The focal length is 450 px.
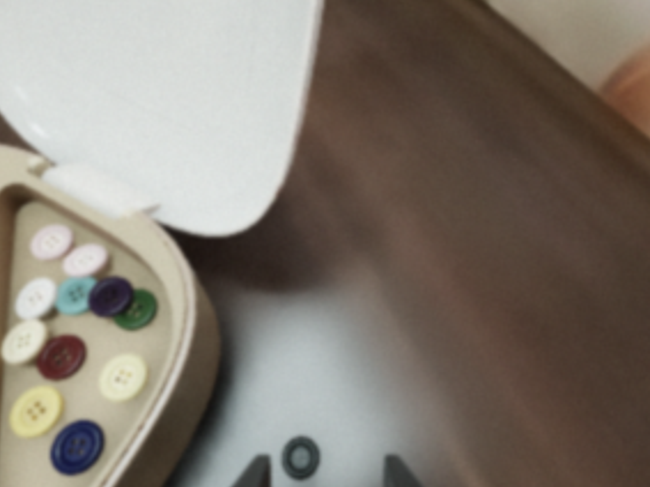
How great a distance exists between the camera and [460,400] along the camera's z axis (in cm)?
14.1

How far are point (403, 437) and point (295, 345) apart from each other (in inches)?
1.72

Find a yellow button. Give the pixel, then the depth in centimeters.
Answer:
(35, 398), 10.9 centimeters

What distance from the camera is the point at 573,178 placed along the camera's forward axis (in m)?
0.181

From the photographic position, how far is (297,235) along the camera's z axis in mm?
169

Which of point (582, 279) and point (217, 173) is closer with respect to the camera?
point (217, 173)

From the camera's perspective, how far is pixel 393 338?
0.494 ft

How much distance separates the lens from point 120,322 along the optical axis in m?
0.116

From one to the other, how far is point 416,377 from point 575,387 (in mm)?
51

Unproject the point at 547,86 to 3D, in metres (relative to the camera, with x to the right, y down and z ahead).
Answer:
(0.109, -0.076, 0.207)

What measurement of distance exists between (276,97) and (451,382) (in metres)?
0.102

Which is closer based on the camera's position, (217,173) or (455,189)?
(217,173)

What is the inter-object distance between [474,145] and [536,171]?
0.028 m

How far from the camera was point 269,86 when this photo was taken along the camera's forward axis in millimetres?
108

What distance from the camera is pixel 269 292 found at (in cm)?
15.9

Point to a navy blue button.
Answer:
(65, 442)

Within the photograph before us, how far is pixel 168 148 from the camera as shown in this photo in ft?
0.449

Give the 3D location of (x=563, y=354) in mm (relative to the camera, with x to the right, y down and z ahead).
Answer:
(81, 37, 147)
